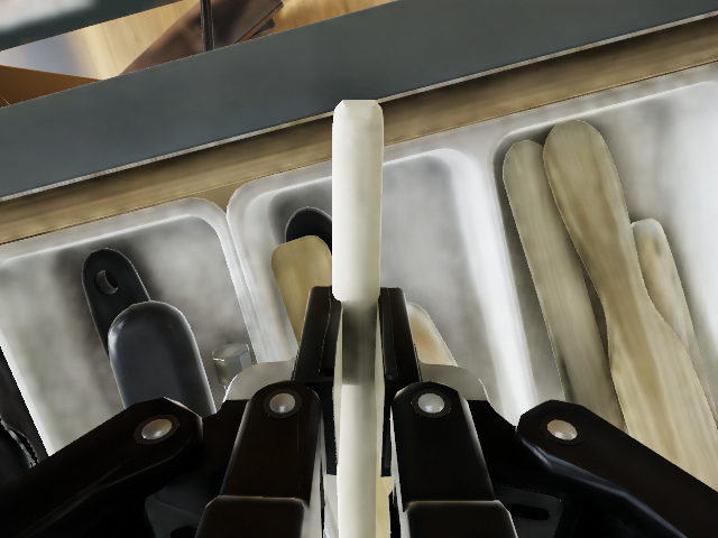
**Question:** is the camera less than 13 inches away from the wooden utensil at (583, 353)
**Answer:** Yes.

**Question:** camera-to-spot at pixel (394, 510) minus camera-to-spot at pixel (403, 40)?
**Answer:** Approx. -0.9 inches.

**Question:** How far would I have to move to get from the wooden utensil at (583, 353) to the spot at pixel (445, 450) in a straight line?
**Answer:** Approx. 7.0 inches.

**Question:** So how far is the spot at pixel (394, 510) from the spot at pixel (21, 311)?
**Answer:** Approx. 7.3 inches.

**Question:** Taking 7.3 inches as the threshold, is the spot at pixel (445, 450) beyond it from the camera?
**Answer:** No.

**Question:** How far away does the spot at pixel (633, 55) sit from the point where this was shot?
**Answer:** Approx. 5.5 inches.

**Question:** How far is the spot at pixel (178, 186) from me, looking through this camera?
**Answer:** Approx. 5.8 inches.

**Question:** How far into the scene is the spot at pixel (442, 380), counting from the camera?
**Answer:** Approx. 3.8 inches.

